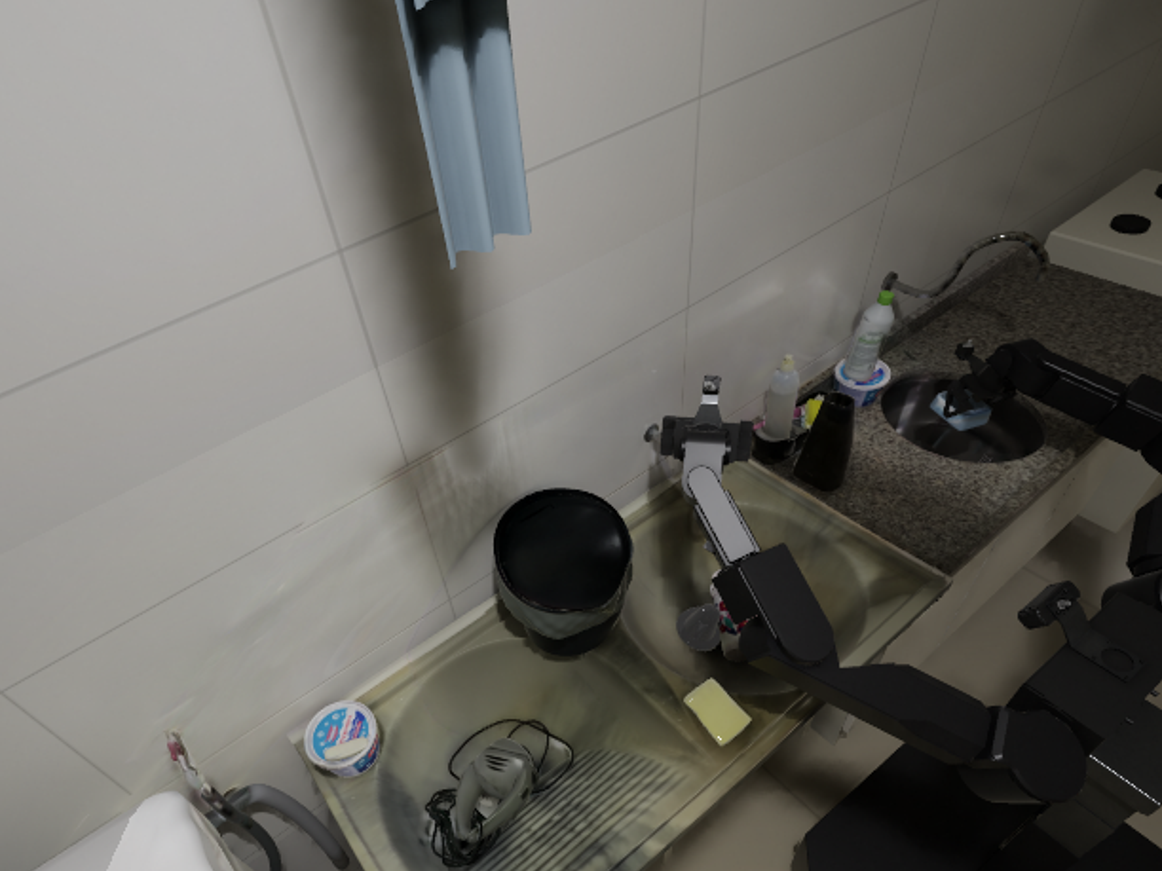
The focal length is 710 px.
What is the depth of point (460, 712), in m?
1.39
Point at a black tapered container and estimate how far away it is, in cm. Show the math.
Pixel: (832, 460)
Opposite edges: (814, 487), (845, 394)
Span in the image = √((845 - 814)² + (487 - 394)²) = 98 px
Physical span ≈ 20.5 cm
Depth = focal length · physical span / span in the image = 710 · 20.5 / 98 = 148.5 cm
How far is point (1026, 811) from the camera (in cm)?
157.7
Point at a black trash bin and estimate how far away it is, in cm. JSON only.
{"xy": [557, 593], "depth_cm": 117.3}
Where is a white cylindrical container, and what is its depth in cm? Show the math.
Pixel: (853, 369)
Opposite edges: (853, 381), (883, 305)
Span in the image = √((883 - 853)² + (381 - 305)²) = 82 px
Physical span ≈ 18.3 cm
Depth = focal length · physical span / span in the image = 710 · 18.3 / 82 = 158.5 cm
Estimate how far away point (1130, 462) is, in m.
2.18
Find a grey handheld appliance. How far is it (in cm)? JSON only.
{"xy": [507, 771], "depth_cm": 128.4}
